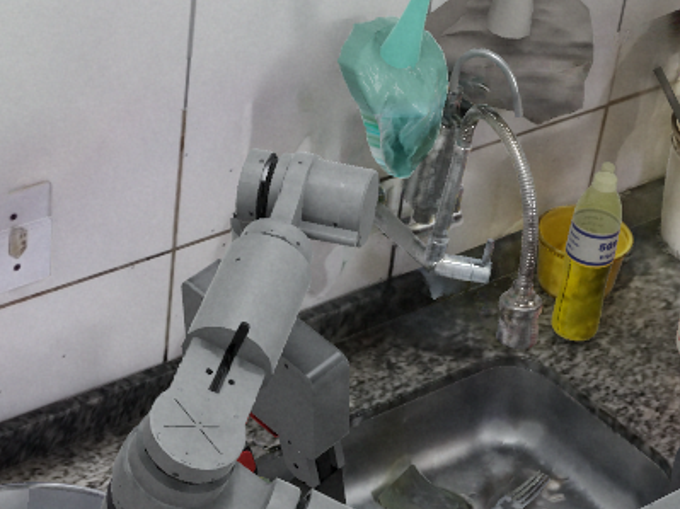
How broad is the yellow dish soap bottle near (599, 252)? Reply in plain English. That'd be about 0.06 metres.
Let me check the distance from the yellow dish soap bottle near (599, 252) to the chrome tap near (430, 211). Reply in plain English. Roughly 0.24 metres in a straight line.
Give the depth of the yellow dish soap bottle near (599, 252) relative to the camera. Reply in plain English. Roughly 2.39 metres from the viewpoint.
